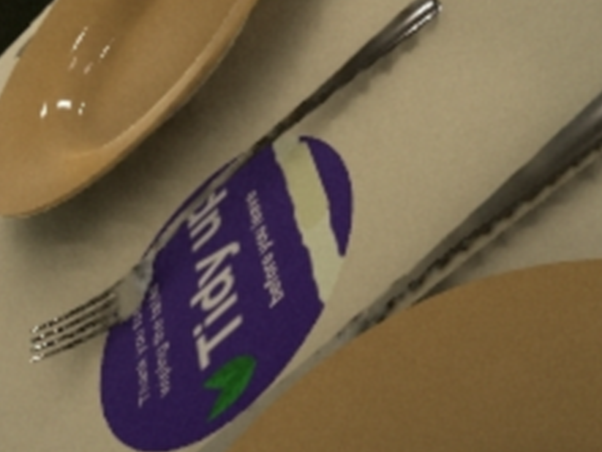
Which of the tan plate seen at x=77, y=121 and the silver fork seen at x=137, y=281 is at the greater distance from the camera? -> The tan plate
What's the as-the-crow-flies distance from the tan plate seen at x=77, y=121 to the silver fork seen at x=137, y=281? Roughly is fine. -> About 16 centimeters
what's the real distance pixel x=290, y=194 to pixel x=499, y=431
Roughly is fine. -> About 16 centimeters
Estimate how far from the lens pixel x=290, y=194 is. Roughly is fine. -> About 39 centimeters
